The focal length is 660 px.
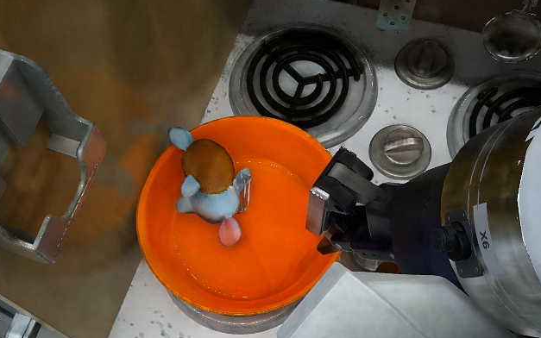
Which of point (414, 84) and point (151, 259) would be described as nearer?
point (151, 259)

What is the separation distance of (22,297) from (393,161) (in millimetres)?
318

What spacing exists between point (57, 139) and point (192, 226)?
19.7 centimetres

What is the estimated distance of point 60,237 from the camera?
12.59 inches

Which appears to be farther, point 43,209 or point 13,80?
point 43,209

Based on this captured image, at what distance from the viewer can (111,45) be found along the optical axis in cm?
38.9

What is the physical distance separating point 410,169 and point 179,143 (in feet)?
0.65

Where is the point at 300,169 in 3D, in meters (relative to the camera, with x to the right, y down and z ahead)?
(0.025, 0.000, 0.535)

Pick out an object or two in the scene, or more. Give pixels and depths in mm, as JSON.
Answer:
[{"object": "hob knob", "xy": [403, 153], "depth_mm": 559}, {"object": "plush toy", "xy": [198, 190], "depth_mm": 519}, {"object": "hanging utensil", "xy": [521, 28], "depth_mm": 525}]

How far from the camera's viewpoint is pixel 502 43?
1.766 feet

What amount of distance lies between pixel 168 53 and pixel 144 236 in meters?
0.14

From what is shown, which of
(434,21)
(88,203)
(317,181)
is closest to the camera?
(317,181)

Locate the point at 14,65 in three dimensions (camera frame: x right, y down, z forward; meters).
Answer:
(-0.111, -0.045, 0.285)

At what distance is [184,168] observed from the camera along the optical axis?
1.625ft

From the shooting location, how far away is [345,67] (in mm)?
592

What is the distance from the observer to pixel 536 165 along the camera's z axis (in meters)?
0.21

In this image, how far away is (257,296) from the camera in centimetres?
50.1

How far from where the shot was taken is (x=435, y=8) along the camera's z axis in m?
0.61
